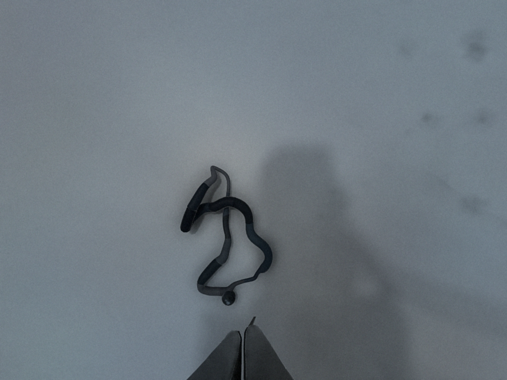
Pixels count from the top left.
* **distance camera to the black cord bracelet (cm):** 10.1
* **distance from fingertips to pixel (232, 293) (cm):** 4.8
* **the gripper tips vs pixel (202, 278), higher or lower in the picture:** lower
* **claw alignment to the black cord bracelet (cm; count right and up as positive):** -3.0, 4.2
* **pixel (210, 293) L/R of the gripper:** left
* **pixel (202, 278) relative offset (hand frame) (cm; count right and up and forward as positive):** -2.6, 0.3, 4.6
